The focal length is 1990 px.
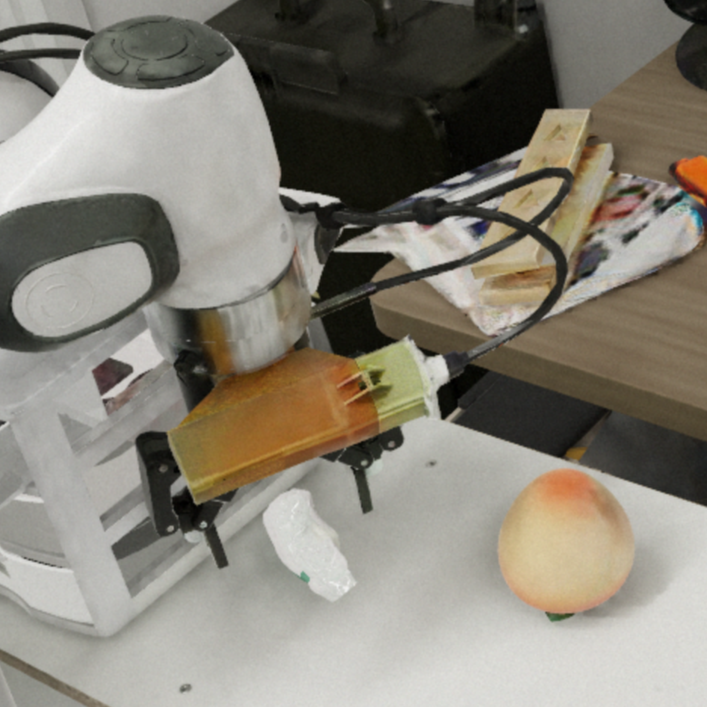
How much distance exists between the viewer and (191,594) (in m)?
1.191

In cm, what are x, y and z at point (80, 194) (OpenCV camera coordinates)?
(-12.8, -7.5, 94.1)

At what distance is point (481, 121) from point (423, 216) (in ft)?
3.990

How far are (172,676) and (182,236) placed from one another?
0.292 metres

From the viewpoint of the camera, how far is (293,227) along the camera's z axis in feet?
3.475

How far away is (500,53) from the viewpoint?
218.9 centimetres

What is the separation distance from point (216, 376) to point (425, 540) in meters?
0.206

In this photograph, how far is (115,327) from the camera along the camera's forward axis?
3.689 feet

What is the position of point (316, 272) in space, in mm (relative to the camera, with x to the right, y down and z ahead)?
(-20, -43, 1070)

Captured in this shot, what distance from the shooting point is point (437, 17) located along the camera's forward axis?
2290mm

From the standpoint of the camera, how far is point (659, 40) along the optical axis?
213.2 centimetres

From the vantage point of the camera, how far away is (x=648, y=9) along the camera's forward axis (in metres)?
2.120

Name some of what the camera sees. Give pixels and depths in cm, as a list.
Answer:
- patterned cloth (633,216): 156.4 cm

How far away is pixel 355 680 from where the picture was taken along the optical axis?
109.6 centimetres
